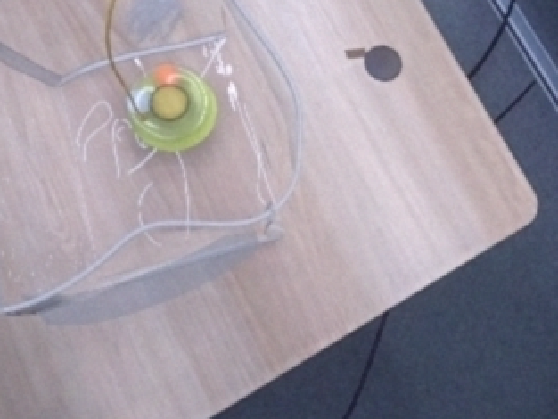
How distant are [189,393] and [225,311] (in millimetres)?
82

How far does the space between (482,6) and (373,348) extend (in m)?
1.032

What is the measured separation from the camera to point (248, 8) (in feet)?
1.757

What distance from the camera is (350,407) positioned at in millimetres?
1148

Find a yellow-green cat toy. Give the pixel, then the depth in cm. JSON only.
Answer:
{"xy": [172, 98], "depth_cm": 45.7}

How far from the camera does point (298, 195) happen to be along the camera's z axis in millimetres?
515

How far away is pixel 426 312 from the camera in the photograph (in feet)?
3.893

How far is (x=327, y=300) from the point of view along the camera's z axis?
50.5cm

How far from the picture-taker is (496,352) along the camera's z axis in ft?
3.881

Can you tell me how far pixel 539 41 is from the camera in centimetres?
124.2

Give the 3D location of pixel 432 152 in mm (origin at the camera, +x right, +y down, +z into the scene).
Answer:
(184, -69, 526)

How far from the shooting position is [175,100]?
458 millimetres

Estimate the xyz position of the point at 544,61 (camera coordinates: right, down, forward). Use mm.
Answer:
(782, -434, 1237)
